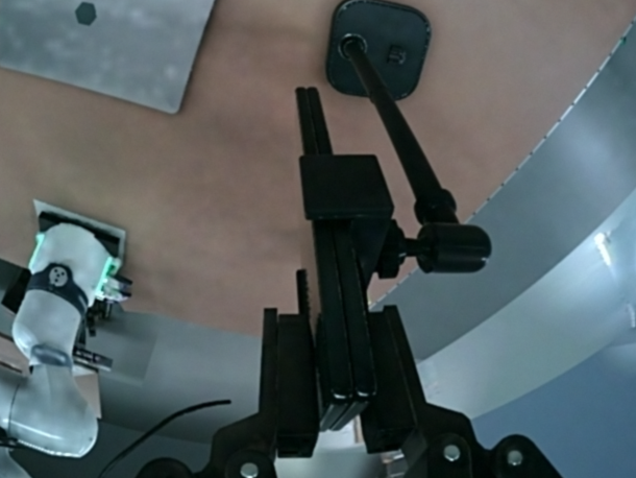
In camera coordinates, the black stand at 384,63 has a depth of 15.0 inches.
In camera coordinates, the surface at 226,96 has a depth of 16.3 inches.
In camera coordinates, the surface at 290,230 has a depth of 23.9 inches.
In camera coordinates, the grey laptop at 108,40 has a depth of 12.5 inches.
